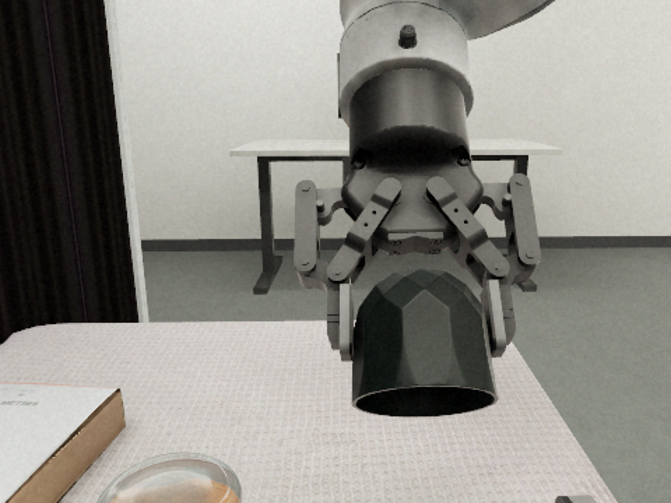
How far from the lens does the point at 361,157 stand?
1.157 ft

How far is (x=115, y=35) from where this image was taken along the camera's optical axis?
1.040 metres

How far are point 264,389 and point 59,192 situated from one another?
0.589 metres

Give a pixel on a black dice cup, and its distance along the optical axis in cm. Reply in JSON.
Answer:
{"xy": [397, 366], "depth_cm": 27.2}

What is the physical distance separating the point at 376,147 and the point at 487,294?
0.347ft

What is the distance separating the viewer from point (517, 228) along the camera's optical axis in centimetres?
32.3

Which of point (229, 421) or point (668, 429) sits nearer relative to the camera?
point (229, 421)

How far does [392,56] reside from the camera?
0.346 metres

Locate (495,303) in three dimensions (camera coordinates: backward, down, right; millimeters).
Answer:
(-305, 28, 84)

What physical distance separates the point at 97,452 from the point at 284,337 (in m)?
0.286

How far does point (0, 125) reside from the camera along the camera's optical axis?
35.94 inches

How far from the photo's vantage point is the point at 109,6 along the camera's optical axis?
3.350ft

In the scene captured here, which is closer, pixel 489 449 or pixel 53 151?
pixel 489 449

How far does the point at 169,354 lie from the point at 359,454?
309 mm

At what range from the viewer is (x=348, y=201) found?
343mm

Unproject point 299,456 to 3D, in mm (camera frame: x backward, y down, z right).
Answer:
(-502, 174, -30)

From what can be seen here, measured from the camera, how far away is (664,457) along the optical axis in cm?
159.0

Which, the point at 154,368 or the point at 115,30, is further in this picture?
the point at 115,30
